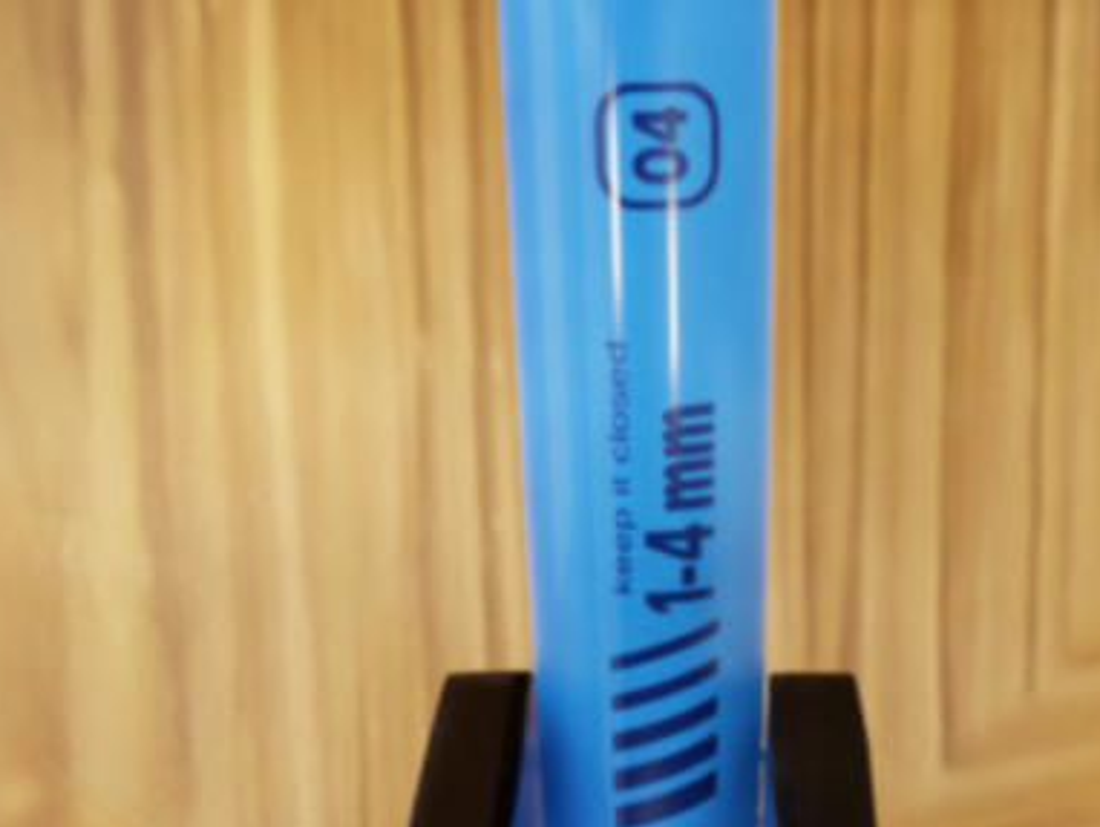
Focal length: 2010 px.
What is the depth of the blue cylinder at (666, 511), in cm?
14.0
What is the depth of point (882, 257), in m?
0.23
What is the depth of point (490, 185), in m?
0.23
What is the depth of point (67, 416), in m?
0.24
